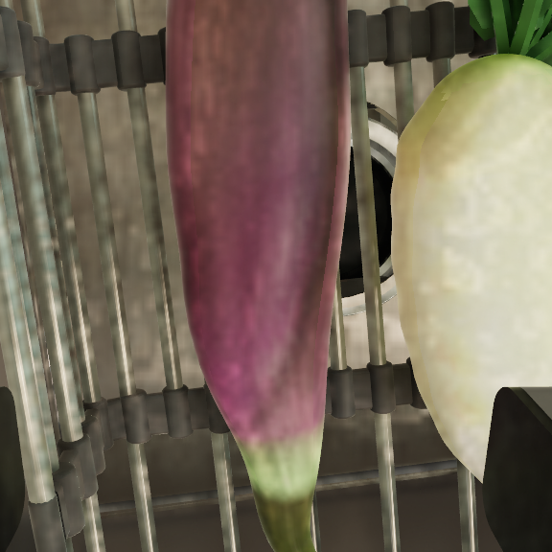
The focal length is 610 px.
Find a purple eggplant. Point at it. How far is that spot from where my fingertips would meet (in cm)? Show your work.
Where the fingertips would meet: pixel (253, 445), depth ≈ 8.6 cm
Purple eggplant: pixel (277, 80), depth ≈ 14.3 cm
Ahead = object depth − fingertip depth = 14.3 − 8.6 = 5.7 cm
Right of the fingertips ≈ 0.6 cm
Down from the fingertips ≈ -7.0 cm
Distance = √(ahead² + right² + down²) = √(5.7² + 0.6² + (-7.0)²) = 9.0 cm
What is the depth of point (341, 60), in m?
0.15
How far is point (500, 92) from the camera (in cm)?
14.8
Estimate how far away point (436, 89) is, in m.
0.16
